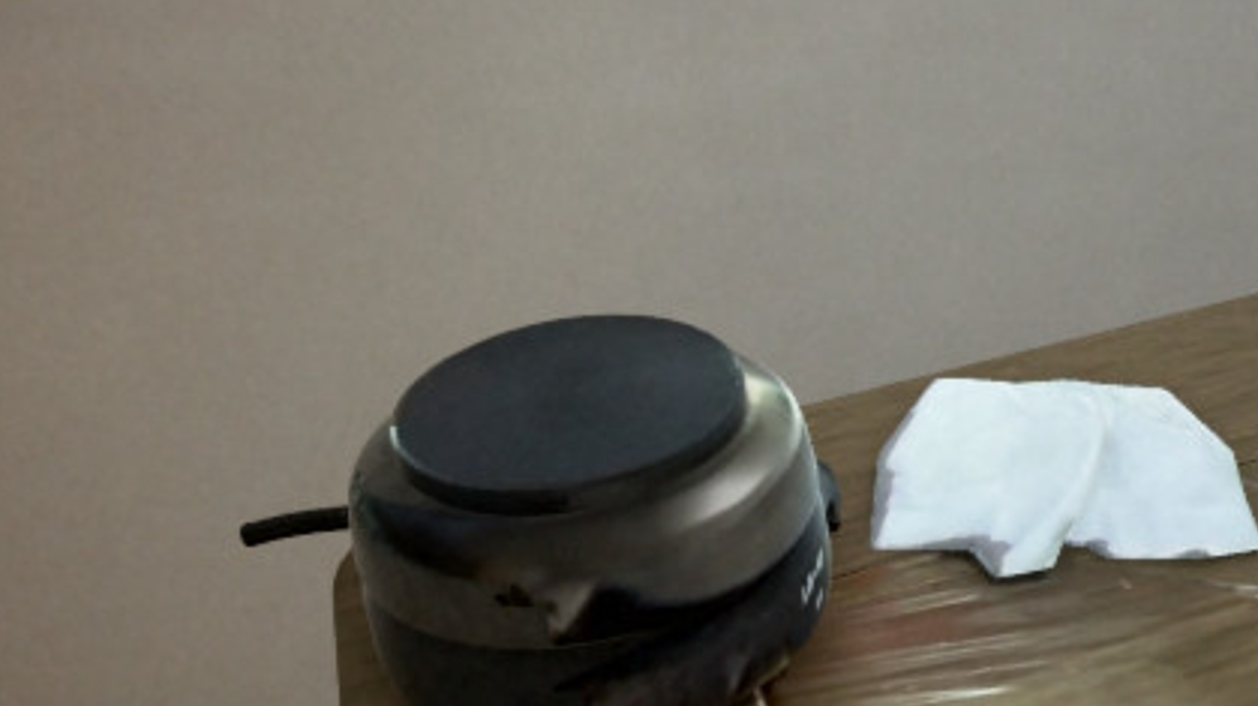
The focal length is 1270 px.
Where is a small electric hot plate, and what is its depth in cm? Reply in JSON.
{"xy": [490, 524], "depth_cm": 33.6}
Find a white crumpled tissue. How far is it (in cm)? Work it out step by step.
Pixel: (1112, 455)
Edges: (876, 474), (1242, 484)
Span in pixels = sqrt((1242 - 876)**2 + (484 - 474)**2) = 366 px
Actual span ~ 12.6 cm
Depth = focal length * actual span / span in pixels = 1270 * 12.6 / 366 = 43.7 cm
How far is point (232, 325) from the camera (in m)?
0.71
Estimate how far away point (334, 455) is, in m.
0.77
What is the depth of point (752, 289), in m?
0.81
